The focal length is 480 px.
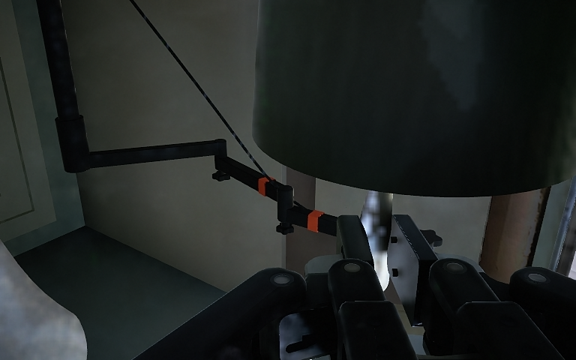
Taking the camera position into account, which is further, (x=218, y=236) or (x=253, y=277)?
(x=218, y=236)

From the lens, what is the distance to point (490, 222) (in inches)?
52.10

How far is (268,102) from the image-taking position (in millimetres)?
97

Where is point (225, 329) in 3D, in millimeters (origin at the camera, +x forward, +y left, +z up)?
(99, 13, -31)

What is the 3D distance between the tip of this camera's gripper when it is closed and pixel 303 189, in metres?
1.50

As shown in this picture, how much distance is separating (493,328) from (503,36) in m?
0.05

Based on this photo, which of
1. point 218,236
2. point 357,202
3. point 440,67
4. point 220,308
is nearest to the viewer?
point 440,67

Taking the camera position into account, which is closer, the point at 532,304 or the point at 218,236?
the point at 532,304

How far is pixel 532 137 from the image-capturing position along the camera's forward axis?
80 mm

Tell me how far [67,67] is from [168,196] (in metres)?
1.44

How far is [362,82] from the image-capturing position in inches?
3.14

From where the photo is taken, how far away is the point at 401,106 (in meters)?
0.08

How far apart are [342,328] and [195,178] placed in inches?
74.30

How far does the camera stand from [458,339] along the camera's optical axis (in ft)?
0.34

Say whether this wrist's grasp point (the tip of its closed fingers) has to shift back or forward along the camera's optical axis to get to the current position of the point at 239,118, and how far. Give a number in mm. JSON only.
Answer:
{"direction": "forward", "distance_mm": 1530}

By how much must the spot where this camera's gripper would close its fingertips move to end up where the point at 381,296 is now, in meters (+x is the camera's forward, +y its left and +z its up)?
(-0.059, 0.008, -0.005)

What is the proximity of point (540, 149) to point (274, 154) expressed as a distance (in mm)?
48

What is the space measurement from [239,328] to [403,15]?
0.223ft

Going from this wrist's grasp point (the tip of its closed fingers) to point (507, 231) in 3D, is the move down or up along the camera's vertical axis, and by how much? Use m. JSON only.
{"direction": "down", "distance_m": 0.117}

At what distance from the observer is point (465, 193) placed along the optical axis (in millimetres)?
82

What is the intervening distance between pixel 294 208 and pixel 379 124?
2.043 feet

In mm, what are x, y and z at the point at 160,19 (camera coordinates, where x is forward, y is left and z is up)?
(1771, 469, 587)

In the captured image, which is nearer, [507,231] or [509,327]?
[509,327]

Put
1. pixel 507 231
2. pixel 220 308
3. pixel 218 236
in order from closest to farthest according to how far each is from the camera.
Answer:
pixel 220 308 < pixel 507 231 < pixel 218 236

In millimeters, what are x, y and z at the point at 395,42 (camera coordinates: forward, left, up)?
(76, -17, 22)

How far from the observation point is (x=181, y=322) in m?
1.89

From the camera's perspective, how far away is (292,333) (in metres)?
0.12
